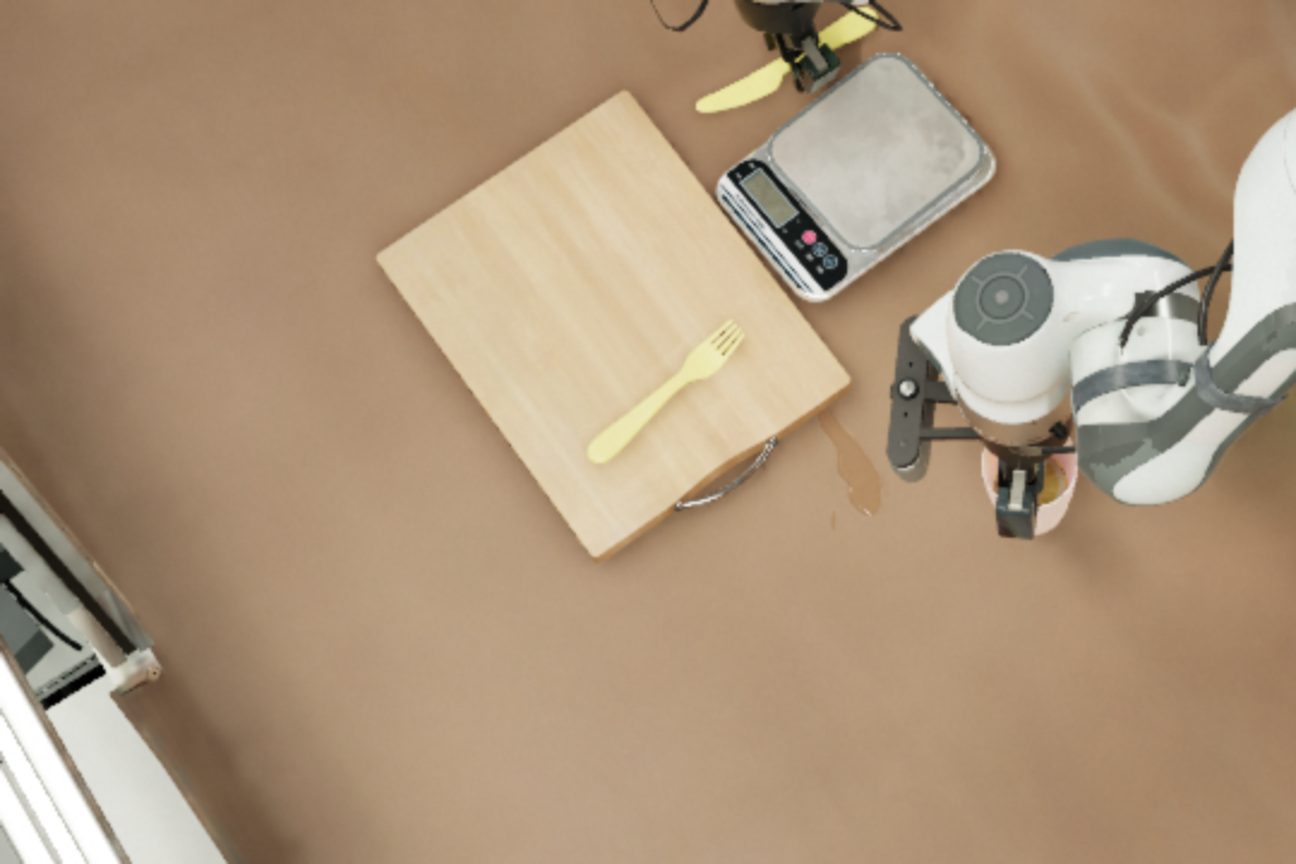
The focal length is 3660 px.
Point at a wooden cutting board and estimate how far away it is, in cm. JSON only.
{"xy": [550, 255], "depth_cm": 304.0}
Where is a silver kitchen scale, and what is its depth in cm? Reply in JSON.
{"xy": [862, 171], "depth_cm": 302.5}
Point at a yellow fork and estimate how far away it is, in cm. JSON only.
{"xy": [610, 438], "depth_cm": 297.1}
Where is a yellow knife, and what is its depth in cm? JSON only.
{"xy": [750, 92], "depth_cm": 309.1}
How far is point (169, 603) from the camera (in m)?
2.982
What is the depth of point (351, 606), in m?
2.967
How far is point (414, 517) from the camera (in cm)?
298.9
